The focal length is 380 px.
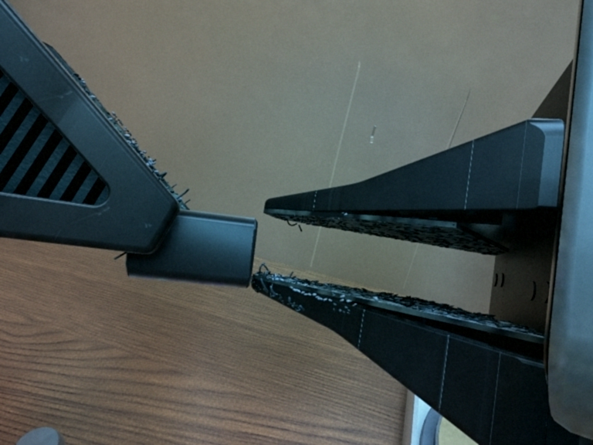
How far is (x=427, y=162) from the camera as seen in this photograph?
0.090m

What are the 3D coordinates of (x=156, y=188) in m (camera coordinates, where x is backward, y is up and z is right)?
(-0.092, 0.008, -0.034)

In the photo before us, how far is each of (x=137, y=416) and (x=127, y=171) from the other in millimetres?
317

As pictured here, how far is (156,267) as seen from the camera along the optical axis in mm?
96

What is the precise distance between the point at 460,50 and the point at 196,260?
0.453 metres

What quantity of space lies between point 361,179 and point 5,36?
46.5 cm

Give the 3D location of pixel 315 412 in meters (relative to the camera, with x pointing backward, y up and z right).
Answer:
(-0.361, -0.179, 0.018)

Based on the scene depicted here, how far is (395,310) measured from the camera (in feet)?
0.291

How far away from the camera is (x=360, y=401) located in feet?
1.246

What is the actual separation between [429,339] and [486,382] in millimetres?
13

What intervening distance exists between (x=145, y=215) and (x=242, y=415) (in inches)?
12.23

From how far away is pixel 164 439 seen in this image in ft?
1.037

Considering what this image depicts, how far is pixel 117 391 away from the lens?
0.351m

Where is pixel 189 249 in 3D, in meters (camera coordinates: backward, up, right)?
(-0.098, -0.007, -0.027)

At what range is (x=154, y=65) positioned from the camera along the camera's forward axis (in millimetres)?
541

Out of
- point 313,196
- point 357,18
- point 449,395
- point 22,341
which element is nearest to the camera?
point 449,395

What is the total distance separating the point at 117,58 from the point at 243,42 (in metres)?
0.197

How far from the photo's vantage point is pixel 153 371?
1.236 feet

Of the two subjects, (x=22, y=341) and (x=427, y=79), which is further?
(x=427, y=79)

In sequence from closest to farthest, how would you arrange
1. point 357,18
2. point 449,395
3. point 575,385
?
point 575,385 < point 449,395 < point 357,18

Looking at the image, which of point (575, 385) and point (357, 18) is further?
point (357, 18)

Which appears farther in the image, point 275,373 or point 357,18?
point 357,18

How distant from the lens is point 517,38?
16.65 inches
